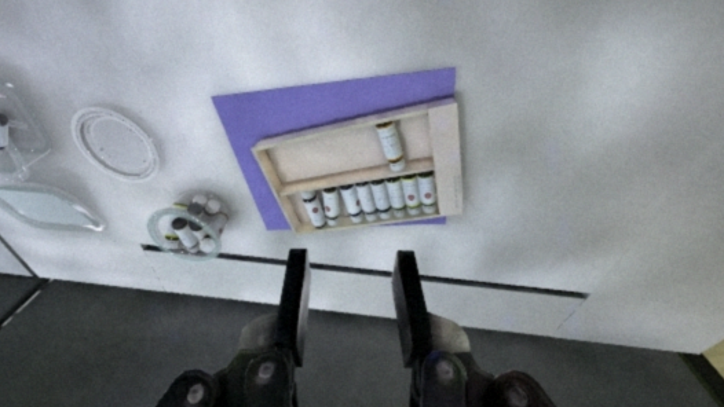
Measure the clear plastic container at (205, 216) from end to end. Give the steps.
Physical span: about 12.7 cm
Edge pixels: (177, 258), (196, 189)
Span in the image = sqrt((196 - 177)^2 + (258 - 189)^2) = 72 px
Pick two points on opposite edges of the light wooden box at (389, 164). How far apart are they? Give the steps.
Physical span: about 28.8 cm
Edge pixels: (267, 182), (460, 155)
Span in the image = sqrt((460 - 267)^2 + (182 - 155)^2) = 195 px
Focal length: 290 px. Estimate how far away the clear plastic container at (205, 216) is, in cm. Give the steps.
Distance from the camera = focal length * physical span / span in the image = 290 * 12.7 / 72 = 51.2 cm
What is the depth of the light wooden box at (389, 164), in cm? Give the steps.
Distance from the camera = focal length * physical span / span in the image = 290 * 28.8 / 195 = 42.8 cm
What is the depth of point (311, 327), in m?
0.705
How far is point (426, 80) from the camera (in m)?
0.370
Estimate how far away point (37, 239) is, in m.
0.651
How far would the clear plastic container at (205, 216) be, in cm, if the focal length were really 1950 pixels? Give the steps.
Distance from the camera = focal length * physical span / span in the image = 1950 * 12.7 / 72 = 344.0 cm
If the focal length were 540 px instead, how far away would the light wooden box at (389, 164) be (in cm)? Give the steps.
Distance from the camera = focal length * physical span / span in the image = 540 * 28.8 / 195 = 79.8 cm
